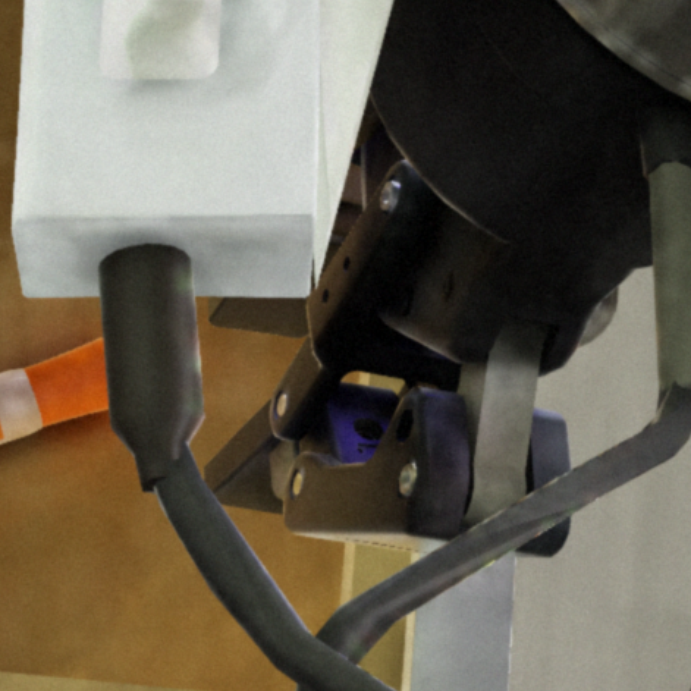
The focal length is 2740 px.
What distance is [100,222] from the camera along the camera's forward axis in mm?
322

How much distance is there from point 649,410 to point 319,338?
103.8cm

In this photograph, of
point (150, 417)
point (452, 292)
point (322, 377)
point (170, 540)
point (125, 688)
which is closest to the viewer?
point (150, 417)

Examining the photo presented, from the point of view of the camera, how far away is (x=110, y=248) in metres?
0.328

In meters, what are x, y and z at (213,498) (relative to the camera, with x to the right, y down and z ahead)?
(-0.015, 0.018, 0.315)

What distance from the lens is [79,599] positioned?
2.197 feet

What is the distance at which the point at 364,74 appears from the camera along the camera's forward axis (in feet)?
1.113

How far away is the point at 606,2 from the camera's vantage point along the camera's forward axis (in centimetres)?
35.4

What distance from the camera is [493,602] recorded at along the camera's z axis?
0.546 metres

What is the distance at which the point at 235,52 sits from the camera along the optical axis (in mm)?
333

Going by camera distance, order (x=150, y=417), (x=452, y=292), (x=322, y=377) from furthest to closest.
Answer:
(x=322, y=377)
(x=452, y=292)
(x=150, y=417)

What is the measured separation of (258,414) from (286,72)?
17.2 cm

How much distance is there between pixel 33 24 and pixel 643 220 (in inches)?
4.20

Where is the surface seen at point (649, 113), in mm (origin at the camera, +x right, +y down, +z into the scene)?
(41, -32, 375)

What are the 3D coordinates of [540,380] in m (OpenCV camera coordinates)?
(0.106, 0.019, 1.486)

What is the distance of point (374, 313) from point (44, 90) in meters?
0.145

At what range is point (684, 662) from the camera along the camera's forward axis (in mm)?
1418

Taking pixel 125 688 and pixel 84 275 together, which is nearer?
pixel 84 275

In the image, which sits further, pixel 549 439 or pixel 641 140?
pixel 549 439

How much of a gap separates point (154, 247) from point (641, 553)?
1.141 m

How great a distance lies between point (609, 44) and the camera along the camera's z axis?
0.359 meters

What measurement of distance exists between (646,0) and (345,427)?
142 millimetres
